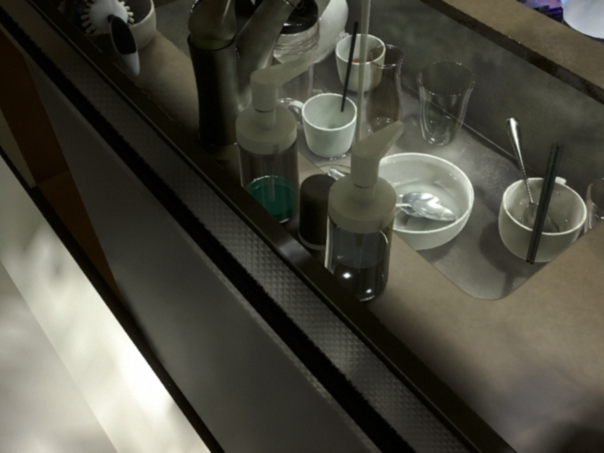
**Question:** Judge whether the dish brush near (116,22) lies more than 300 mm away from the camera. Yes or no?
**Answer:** Yes.

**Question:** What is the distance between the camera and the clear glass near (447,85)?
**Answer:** 1003 mm.

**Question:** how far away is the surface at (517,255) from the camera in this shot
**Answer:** 843 mm.

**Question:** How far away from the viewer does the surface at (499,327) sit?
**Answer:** 572 mm.

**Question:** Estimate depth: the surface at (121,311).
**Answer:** 1693 mm.

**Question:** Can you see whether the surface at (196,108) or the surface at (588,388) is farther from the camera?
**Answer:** The surface at (196,108).

